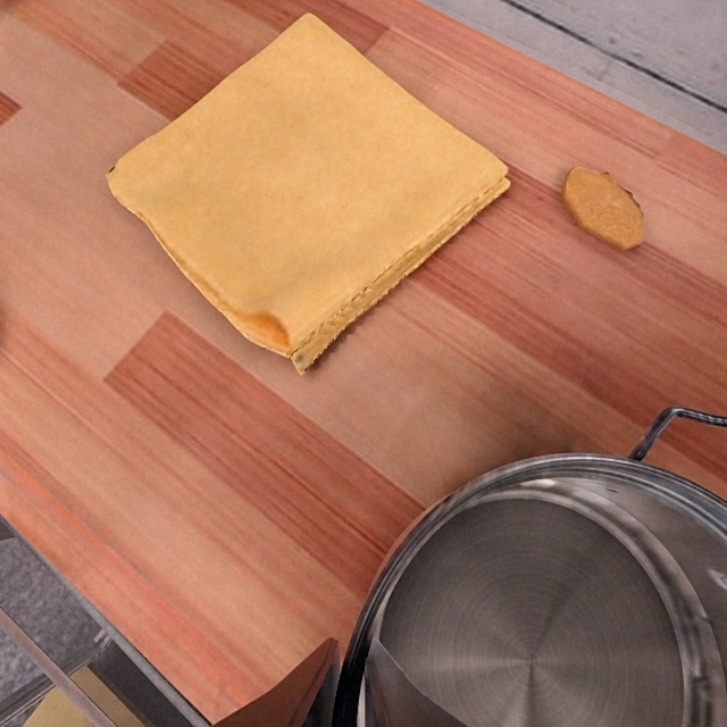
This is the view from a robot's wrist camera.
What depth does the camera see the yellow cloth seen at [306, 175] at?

13.2 centimeters

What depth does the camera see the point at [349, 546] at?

11.0 centimeters

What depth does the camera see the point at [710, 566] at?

8.4 centimeters

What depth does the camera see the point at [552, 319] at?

12.6 centimeters

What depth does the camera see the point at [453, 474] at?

11.5 centimeters

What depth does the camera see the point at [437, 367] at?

12.3 centimeters

